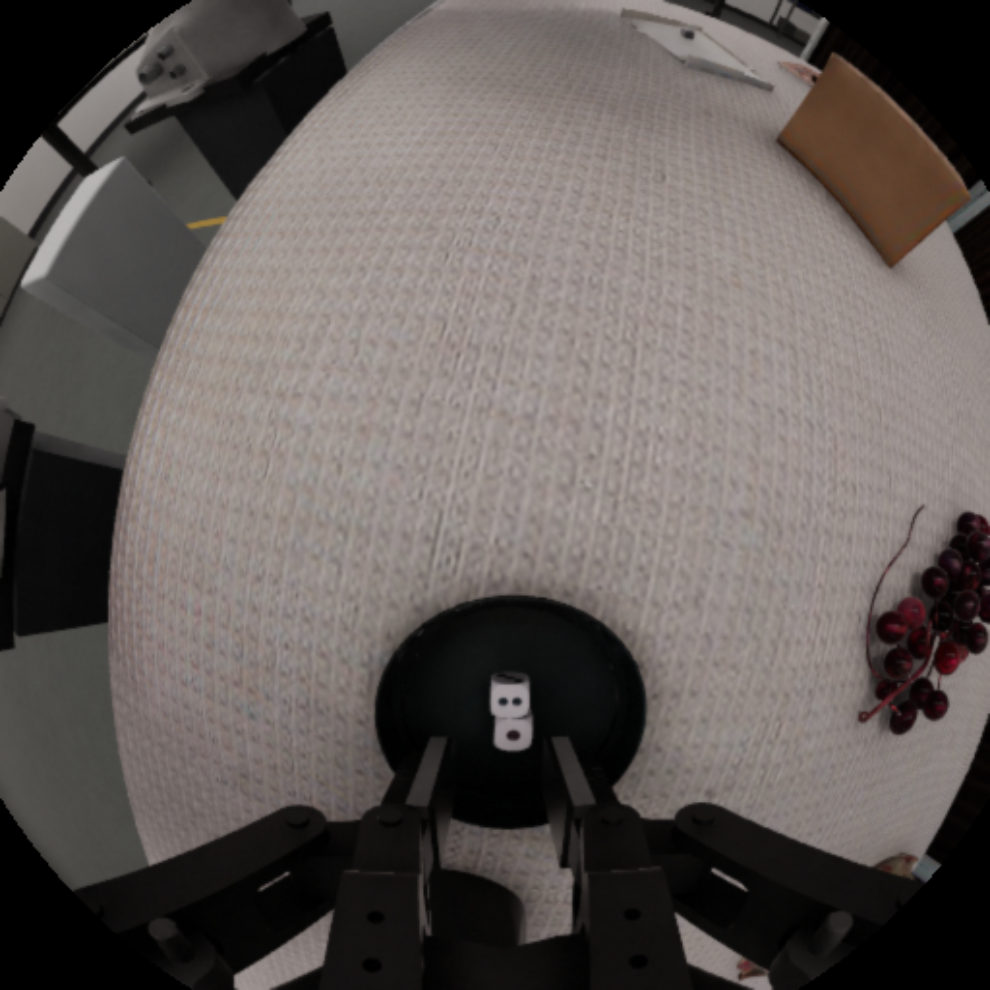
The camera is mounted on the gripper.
depth of the small white die located at (505, 729)
0.105 meters

What up/down adjustment of the end effector, in its own frame, centers it on the small white die located at (505, 729)?
0.011 meters up

Before grasping, in my camera's picture, do I need to go up or down to point straight at the white die located at (505, 685)?
Up

Which direction along each gripper axis, and how far, to get the fingertips on pixel (797, 236)?
0.165 meters to the right, then 0.226 meters up, then 0.024 meters forward

Can you tell me the distance from the gripper's fingers to pixel (938, 536)?
0.258 meters

What lateral offset do the fingertips have to make up to be aligned with the small white die located at (505, 729)?
0.002 meters to the right

Give the distance from the end effector fingertips to pixel (820, 526).
0.152 meters

I need the approach-axis distance from the fingertips to the white die located at (505, 685).
0.009 meters

